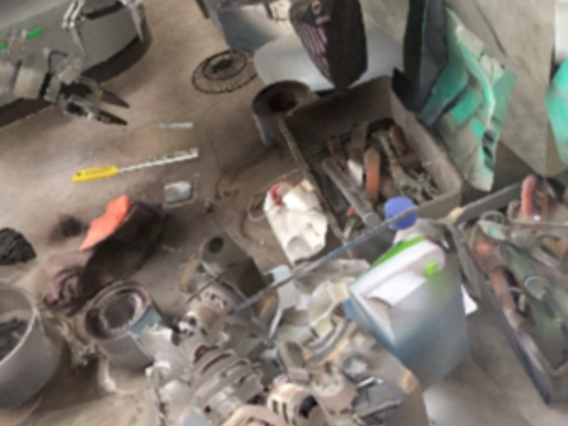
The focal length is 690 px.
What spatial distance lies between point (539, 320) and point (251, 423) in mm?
389

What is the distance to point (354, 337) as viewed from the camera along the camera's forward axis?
855 mm

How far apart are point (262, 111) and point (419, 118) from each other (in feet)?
1.08

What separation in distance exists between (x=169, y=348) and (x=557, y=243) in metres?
0.55

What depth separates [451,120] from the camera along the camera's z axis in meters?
1.15

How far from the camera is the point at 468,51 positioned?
102.9 centimetres

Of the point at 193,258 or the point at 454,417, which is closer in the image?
the point at 454,417

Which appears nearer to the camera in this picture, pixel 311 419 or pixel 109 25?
pixel 311 419

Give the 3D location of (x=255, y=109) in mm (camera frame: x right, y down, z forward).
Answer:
(-55, -206, 1388)

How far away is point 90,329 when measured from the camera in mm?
1106

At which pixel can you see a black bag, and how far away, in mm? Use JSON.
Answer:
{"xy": [335, 28], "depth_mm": 1221}

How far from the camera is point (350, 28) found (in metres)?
1.20

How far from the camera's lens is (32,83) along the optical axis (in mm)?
1375

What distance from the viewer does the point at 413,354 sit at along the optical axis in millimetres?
854

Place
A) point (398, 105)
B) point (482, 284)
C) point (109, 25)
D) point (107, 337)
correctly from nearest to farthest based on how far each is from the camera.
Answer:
point (482, 284)
point (107, 337)
point (398, 105)
point (109, 25)

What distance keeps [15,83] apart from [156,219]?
0.37 meters

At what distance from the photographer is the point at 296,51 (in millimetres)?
1537

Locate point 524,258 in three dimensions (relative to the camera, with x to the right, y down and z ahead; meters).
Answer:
(0.313, 0.059, 0.867)
